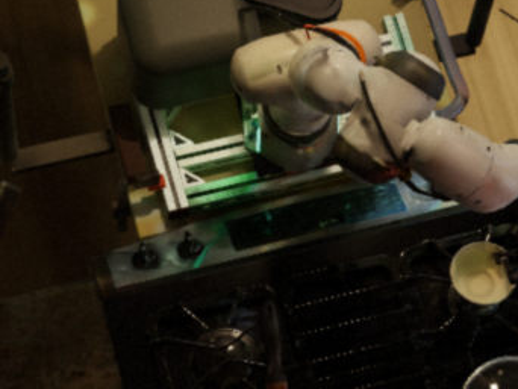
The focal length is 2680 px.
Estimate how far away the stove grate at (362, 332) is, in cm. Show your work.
Physical size: about 21.3 cm
Opposite edges: (295, 352), (414, 317)
Apparent size = sqrt((414 - 295)^2 + (352 - 317)^2) = 124 px
Depth = focal length * physical size / apparent size = 2680 * 21.3 / 124 = 460.4 cm
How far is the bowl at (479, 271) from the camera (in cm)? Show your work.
Physical size: about 11.2 cm
Opposite edges: (473, 242), (488, 307)
Apparent size = sqrt((488 - 473)^2 + (307 - 242)^2) = 67 px
Depth = focal length * physical size / apparent size = 2680 * 11.2 / 67 = 448.0 cm
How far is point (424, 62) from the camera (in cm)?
412.5
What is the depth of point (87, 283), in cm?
455.7
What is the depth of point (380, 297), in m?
4.59
